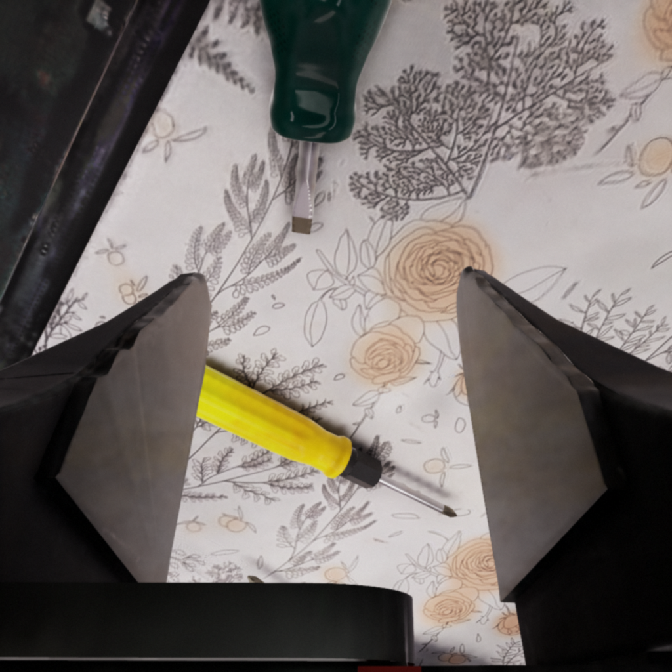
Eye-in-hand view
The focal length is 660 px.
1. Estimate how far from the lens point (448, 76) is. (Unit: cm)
19.8 centimetres.
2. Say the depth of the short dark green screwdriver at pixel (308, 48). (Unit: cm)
16.6 centimetres.
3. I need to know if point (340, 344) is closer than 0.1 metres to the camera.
No.
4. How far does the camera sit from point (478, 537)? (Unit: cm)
32.2 centimetres.
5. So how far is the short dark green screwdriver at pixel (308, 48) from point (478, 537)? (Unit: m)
0.242 metres.
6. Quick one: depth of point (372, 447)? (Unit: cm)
28.7 centimetres.
